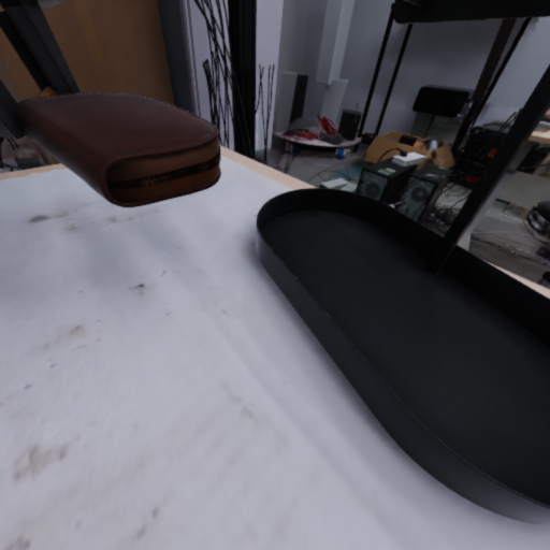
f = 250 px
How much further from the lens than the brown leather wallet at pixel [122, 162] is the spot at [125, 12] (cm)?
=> The spot at [125, 12] sits deeper in the scene than the brown leather wallet at pixel [122, 162], by 116.3 centimeters.
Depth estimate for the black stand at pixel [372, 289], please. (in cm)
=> The black stand at pixel [372, 289] has a depth from the camera of 21.2 centimeters.
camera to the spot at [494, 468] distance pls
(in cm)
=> Measured from the camera, the spot at [494, 468] is 12.4 centimeters away.
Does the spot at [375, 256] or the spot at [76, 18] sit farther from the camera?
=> Of the spot at [375, 256] and the spot at [76, 18], the one with the larger depth is the spot at [76, 18].
